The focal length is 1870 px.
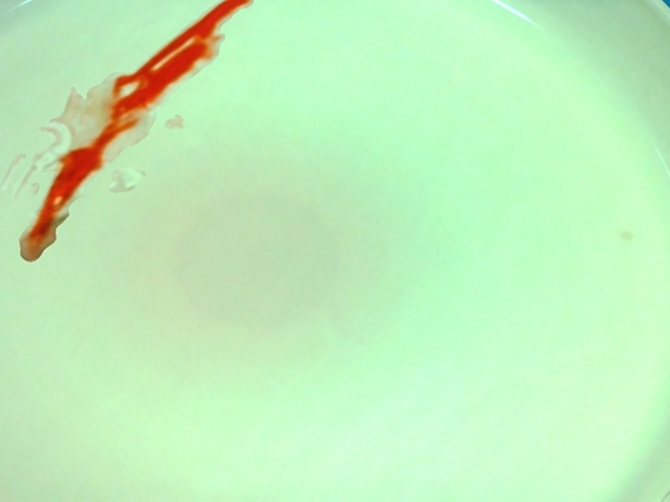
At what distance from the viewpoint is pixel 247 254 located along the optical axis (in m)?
0.348

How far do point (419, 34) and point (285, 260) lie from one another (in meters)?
0.063

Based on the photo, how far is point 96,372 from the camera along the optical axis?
1.089 ft

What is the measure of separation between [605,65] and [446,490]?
4.00 inches

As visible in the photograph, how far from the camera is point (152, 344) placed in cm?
33.6

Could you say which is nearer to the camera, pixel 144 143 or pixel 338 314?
pixel 338 314

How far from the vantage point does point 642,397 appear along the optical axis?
331mm

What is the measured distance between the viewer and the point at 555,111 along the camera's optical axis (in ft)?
1.215

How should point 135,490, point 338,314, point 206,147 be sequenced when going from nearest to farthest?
point 135,490 → point 338,314 → point 206,147

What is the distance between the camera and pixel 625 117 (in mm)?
369

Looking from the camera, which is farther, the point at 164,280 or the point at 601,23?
the point at 601,23

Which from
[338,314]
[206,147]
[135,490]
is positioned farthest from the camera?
[206,147]

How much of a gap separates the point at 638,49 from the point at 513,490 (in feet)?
0.322

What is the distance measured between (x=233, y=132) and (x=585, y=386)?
0.087 metres

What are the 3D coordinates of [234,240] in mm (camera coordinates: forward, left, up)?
(350, 19, 2)

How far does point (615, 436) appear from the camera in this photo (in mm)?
326

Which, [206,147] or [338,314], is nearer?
[338,314]

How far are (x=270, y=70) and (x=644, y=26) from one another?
0.075 m

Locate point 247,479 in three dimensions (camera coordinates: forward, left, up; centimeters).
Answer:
(32.0, 1.5, -3.9)

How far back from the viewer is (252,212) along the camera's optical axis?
1.161ft

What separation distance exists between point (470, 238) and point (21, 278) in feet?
0.275

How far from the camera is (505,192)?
358mm

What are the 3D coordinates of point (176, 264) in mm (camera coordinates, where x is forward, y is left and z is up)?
(346, 29, -3)
